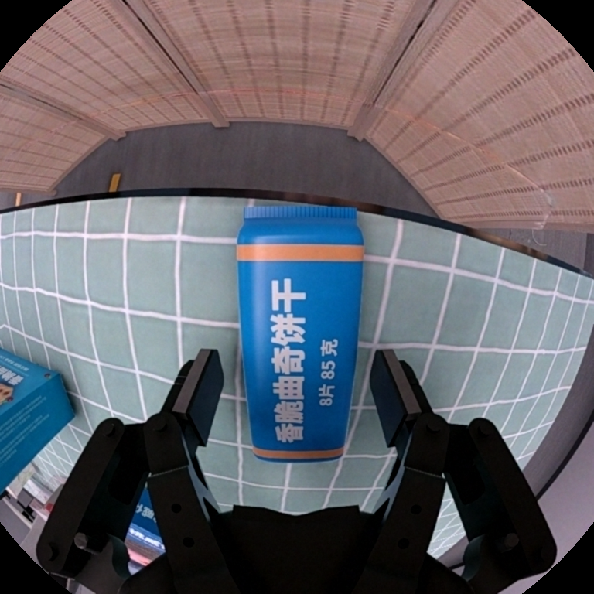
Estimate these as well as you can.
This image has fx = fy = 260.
How far is point <87, 303> from where the picture was taken? (Unit: cm) Number only.
Answer:
13.9
Which is the more distant of point <112, 385> and point <251, 335>?
Answer:
point <112, 385>
Tell me the distance from the viewpoint to point <328, 436>. (Unit: cm) Number only.
Answer:
11.7
Is the biscuit packet @ <288, 338> at less than 7 centimeters from the camera?
Answer:
Nope.
